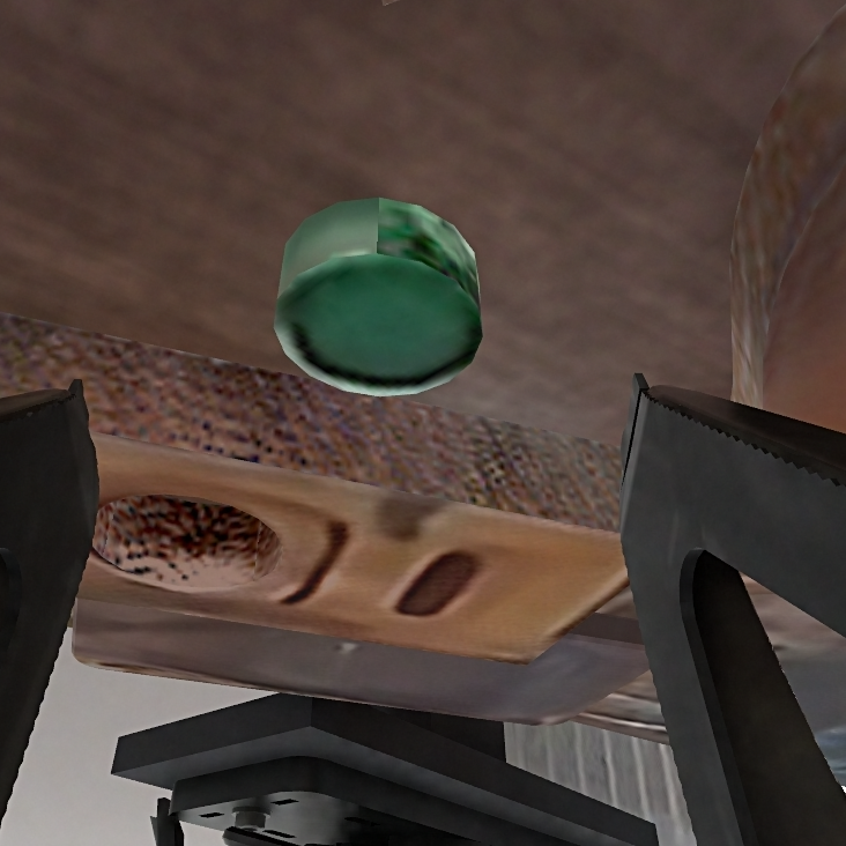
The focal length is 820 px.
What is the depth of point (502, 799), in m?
0.290
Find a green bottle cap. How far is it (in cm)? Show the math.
Pixel: (387, 292)
Edges: (279, 282), (480, 312)
Size in the image = sqrt((480 - 279)^2 + (312 - 282)^2) = 203 px
Real size: about 2.7 cm
Depth = focal length * real size / size in the image = 820 * 2.7 / 203 = 10.9 cm
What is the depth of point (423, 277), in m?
0.103
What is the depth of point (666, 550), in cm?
6.9
